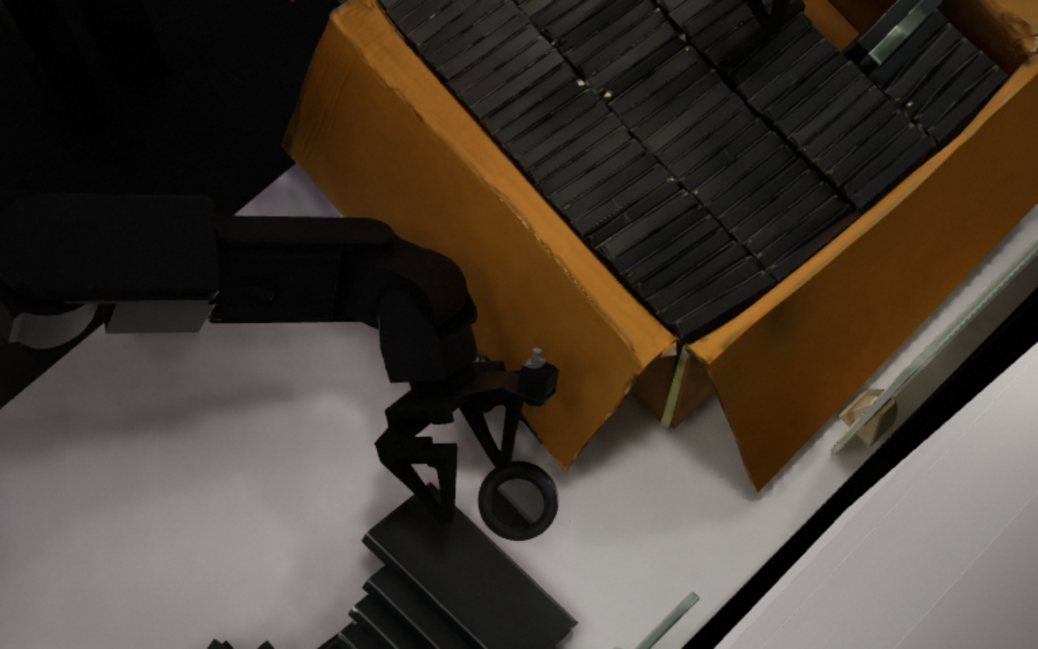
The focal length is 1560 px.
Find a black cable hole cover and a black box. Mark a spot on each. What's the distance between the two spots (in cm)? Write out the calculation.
Black cable hole cover: at (492, 479), depth ≈ 142.7 cm
Black box: at (429, 549), depth ≈ 136.3 cm
Offset across the image ≈ 7.8 cm
Depth offset = 142.7 - 136.3 = 6.4 cm
Straight-line distance = sqrt(offset across the image^2 + depth offset^2) = sqrt(7.8^2 + 6.4^2) = 10.1 cm
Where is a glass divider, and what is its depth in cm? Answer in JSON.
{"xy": [877, 421], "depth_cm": 140.2}
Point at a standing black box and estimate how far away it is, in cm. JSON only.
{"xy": [910, 104], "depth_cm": 133.1}
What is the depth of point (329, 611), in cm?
138.8
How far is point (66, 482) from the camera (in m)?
1.417
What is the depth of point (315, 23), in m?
2.065
